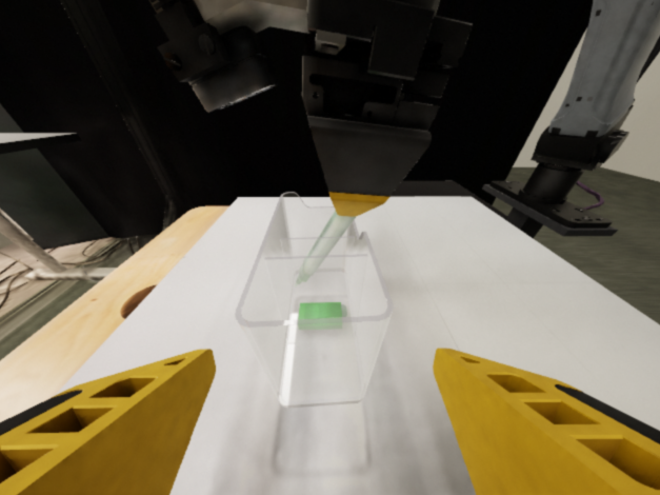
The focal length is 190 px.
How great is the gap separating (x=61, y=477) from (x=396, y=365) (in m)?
0.161

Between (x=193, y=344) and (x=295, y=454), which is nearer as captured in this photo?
(x=295, y=454)

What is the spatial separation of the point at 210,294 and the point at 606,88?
52.1cm

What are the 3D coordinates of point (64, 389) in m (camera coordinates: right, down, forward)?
(-0.189, 0.101, 0.142)

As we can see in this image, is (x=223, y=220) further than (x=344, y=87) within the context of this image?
Yes

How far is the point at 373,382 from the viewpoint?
143 millimetres

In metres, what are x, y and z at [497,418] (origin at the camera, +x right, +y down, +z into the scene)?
(0.046, 0.047, 0.054)

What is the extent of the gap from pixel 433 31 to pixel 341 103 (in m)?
0.040

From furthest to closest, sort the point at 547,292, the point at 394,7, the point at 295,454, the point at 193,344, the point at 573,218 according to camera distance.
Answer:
the point at 573,218, the point at 547,292, the point at 193,344, the point at 295,454, the point at 394,7

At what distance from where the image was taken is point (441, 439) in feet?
0.392

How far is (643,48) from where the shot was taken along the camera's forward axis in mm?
199

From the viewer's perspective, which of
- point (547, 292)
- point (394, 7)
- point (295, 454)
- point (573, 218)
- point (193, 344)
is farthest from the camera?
point (573, 218)

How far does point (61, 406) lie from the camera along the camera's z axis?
5.0 centimetres

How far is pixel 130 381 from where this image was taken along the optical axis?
0.206 ft

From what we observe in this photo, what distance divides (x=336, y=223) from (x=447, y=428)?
15.4cm

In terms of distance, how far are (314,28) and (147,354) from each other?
23.4 centimetres

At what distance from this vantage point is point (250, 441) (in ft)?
0.393

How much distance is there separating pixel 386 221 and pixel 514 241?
183 mm

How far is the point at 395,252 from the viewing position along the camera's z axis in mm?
264

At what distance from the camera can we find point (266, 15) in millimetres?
93

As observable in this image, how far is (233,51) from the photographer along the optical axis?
9.3 centimetres

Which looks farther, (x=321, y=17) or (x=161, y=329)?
(x=161, y=329)

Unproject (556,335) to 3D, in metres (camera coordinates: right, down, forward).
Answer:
(0.200, 0.077, 0.171)
